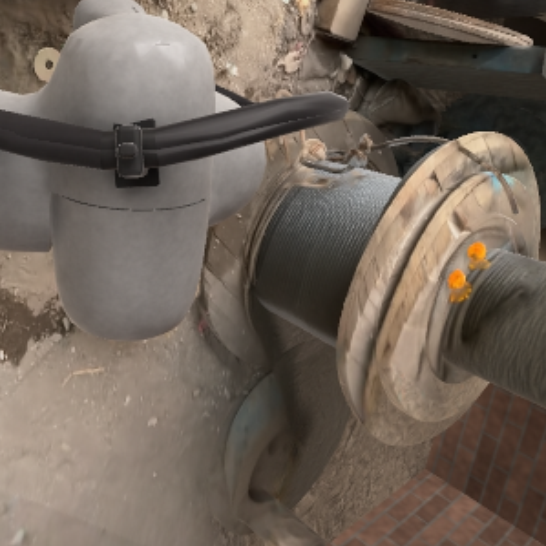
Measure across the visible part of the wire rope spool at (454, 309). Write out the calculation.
True size ≈ 71.8 cm
Edges: (402, 447), (517, 144)
Size in the image = √((517 − 402)² + (447 − 144)²) = 324 px
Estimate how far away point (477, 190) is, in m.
1.173
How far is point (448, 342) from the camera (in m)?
1.161
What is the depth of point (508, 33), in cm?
134.2
